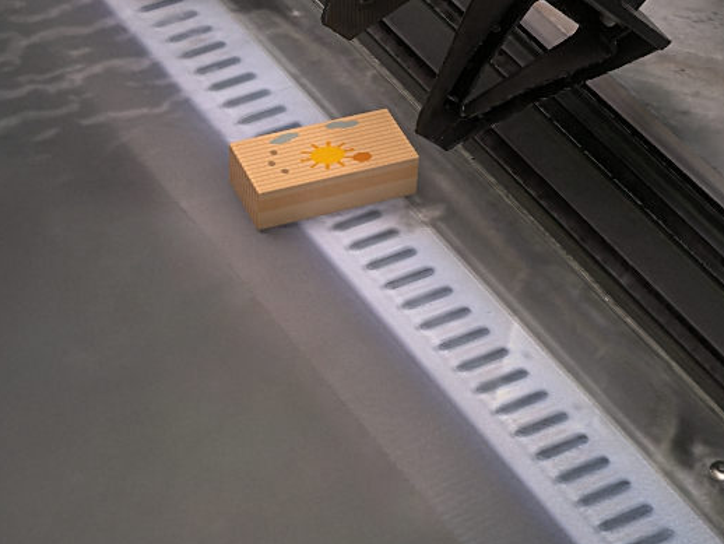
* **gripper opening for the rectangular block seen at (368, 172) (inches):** 1.3
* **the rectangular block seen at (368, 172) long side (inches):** 2.4
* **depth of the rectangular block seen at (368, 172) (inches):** 32.1
